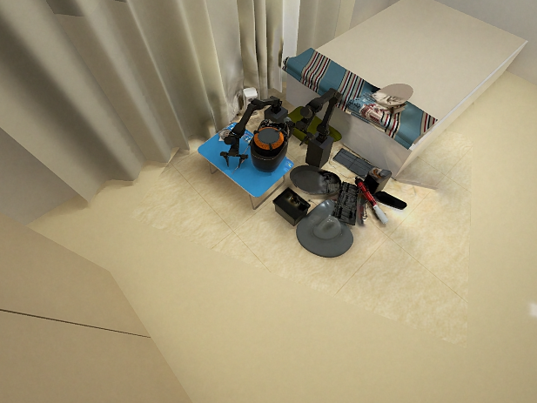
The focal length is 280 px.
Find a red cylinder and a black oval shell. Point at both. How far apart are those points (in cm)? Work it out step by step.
Red cylinder: pixel (379, 212), depth ≈ 206.1 cm
Black oval shell: pixel (320, 184), depth ≈ 226.2 cm
Difference in the image plane ≈ 46.0 cm
Depth difference = 226.2 − 206.1 = 20.1 cm
Total distance = √(difference in the image plane² + depth difference²) = √(46.0² + 20.1²) = 50.2 cm
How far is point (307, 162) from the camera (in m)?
2.35
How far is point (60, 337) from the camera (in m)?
0.88
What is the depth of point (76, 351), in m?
0.90
